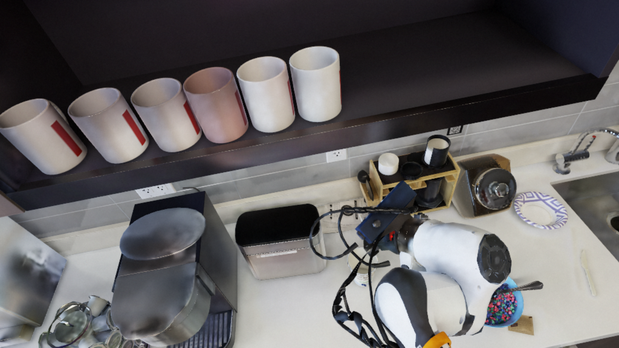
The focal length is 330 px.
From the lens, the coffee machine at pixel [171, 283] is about 29.3 inches away.
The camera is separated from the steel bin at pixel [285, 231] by 36.6 inches.
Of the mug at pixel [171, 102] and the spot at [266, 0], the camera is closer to the mug at pixel [171, 102].
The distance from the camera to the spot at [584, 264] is 38.6 inches.
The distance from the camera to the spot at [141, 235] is 32.6 inches.
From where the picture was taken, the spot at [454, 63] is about 25.5 inches away.
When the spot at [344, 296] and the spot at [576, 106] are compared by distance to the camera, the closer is the spot at [344, 296].
